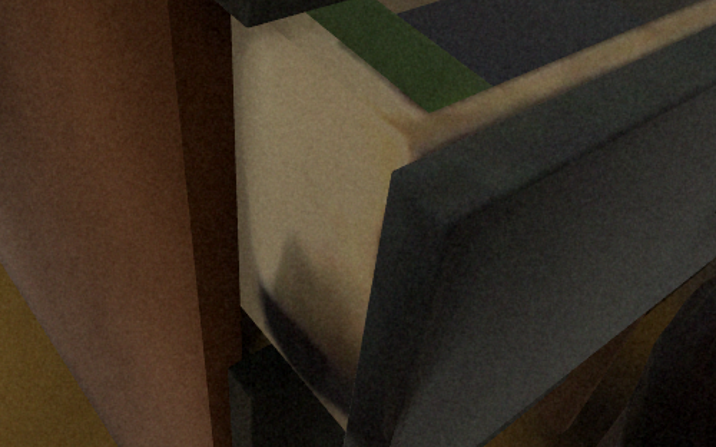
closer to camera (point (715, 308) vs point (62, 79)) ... point (62, 79)
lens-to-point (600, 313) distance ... 25.6 cm
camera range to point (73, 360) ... 59.8 cm
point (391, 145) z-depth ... 15.6 cm
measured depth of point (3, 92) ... 35.5 cm
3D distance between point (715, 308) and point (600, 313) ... 16.9 cm
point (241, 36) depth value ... 19.2 cm
